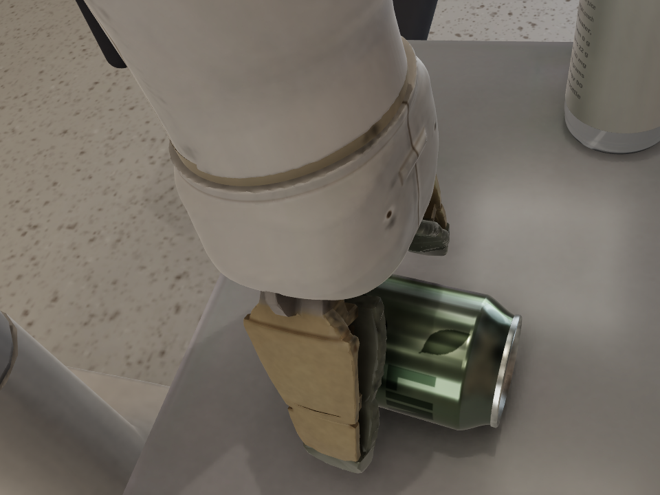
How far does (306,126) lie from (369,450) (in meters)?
0.16

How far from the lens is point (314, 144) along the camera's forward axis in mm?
174

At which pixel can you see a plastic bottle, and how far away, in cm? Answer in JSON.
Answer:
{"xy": [611, 38], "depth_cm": 35.3}

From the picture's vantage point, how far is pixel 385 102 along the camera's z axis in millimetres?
181

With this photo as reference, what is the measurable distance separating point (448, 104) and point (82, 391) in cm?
56.1

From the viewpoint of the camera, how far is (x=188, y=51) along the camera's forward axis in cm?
13.5

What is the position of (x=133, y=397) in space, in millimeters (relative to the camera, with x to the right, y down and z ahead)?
(-312, 239, 1030)

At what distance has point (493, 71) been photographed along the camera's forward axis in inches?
19.20

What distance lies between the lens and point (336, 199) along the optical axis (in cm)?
18.3

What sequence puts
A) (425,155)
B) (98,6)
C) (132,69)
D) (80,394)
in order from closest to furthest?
(98,6) < (132,69) < (425,155) < (80,394)

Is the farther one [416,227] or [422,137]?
[416,227]

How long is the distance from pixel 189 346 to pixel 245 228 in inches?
8.06

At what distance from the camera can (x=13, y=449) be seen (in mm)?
668

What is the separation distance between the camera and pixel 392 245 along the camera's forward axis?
0.21 meters

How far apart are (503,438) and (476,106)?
0.25 meters

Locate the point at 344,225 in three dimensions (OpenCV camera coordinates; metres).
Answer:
(0.004, -0.006, 0.188)

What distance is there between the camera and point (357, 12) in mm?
145

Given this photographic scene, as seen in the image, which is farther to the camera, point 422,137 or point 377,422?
point 377,422
